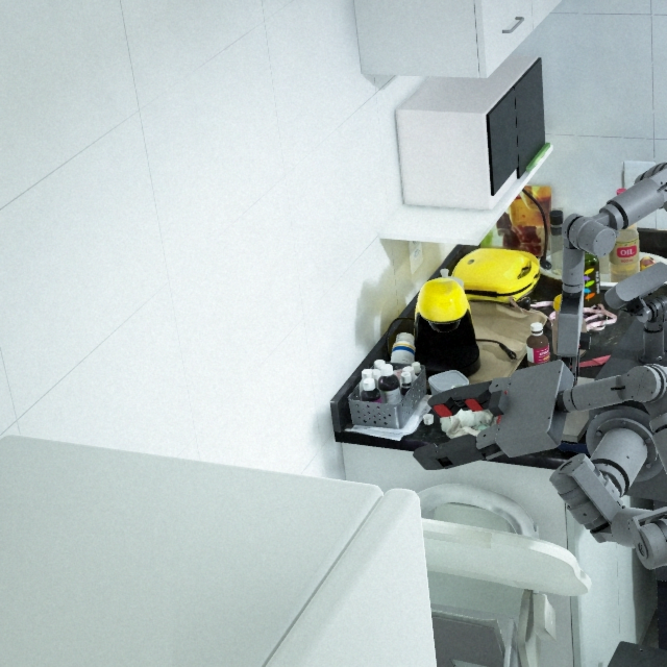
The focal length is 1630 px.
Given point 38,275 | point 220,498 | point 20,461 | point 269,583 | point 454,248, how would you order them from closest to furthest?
1. point 269,583
2. point 220,498
3. point 20,461
4. point 38,275
5. point 454,248

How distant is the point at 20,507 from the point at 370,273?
1765 millimetres

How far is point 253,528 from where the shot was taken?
88.88 inches

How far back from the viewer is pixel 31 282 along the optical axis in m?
2.682

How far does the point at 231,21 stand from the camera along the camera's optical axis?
3.230 meters

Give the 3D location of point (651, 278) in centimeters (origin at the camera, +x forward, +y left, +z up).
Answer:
(330.3, -64.5, 11.1)

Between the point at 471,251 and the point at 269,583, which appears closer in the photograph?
the point at 269,583

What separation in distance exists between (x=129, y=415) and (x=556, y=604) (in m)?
1.365

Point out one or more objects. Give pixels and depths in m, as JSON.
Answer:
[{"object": "microwave oven", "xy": [454, 128], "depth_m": 3.994}, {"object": "pink strip", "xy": [593, 307], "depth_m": 4.287}]

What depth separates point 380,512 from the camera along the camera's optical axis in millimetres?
2259

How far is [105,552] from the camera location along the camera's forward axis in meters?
2.245

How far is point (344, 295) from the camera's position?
12.698 ft

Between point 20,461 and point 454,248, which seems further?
point 454,248

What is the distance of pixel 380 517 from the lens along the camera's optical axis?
224.8 cm

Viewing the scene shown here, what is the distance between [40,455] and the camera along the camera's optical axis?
250.0 cm

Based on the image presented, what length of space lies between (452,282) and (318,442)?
1.750 ft

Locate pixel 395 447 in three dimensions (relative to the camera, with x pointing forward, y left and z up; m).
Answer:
(3.838, -0.146, -0.269)

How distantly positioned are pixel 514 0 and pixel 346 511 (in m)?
1.921
